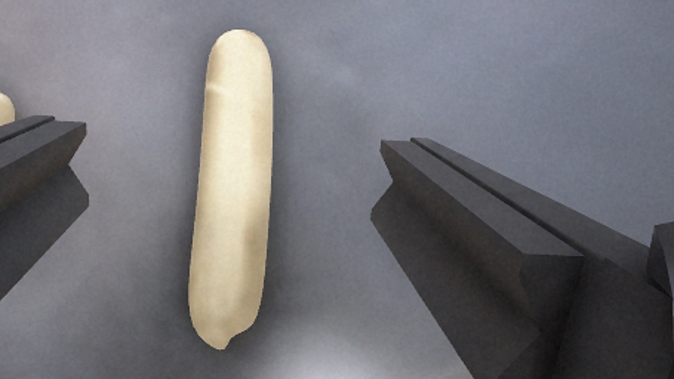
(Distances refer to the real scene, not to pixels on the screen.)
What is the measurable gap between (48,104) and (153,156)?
0.159 ft

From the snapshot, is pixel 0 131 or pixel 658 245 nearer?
pixel 658 245

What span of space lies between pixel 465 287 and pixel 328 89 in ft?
0.411

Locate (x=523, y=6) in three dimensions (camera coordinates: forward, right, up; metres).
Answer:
(0.217, 0.089, 0.091)

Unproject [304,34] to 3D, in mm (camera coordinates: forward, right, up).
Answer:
(185, -16, 70)

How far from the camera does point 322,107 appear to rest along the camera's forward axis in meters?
0.178

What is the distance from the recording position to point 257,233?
139 mm

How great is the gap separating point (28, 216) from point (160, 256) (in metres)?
0.079

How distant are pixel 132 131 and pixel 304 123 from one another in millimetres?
70

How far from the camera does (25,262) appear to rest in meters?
0.068

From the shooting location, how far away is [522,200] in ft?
0.232

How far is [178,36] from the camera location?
0.171 meters

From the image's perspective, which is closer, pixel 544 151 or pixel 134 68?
pixel 134 68

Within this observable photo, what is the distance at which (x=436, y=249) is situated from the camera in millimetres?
83

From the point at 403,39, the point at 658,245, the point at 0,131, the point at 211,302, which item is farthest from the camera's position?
the point at 403,39

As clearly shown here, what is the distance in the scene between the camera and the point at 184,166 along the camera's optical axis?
0.158 meters

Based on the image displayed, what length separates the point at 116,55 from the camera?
0.162 m
